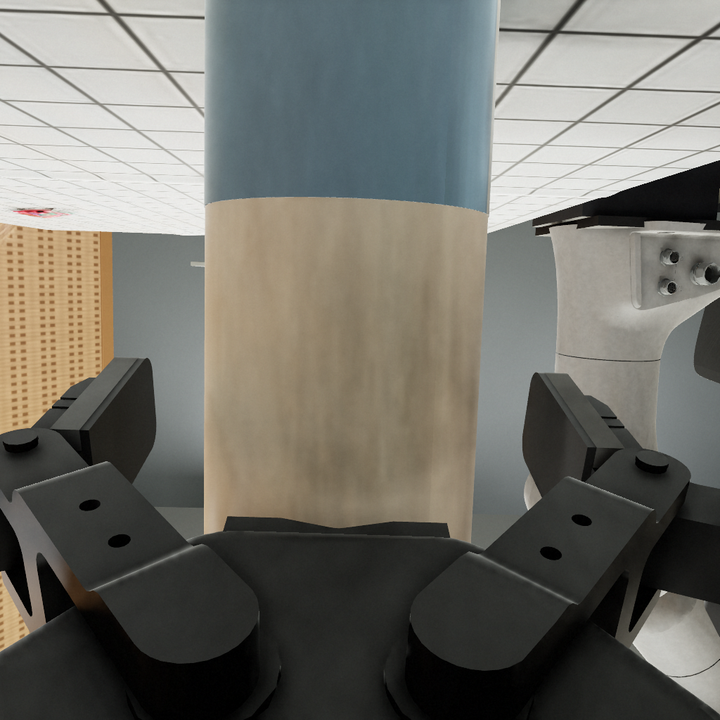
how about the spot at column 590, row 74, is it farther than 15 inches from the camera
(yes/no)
No

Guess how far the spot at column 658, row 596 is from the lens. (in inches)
4.4 inches

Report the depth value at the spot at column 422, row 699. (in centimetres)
6.3 centimetres

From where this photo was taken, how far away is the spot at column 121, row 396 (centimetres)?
12.9 centimetres

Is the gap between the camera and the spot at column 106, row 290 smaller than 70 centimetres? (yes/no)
No

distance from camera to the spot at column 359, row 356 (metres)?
0.125 metres

